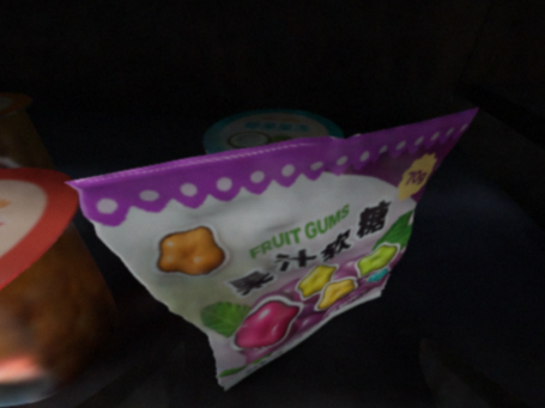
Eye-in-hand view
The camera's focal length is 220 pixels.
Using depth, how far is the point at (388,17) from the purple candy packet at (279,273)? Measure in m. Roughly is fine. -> 0.33
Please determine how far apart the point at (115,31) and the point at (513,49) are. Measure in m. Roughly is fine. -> 0.52
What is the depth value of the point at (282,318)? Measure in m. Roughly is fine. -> 0.09
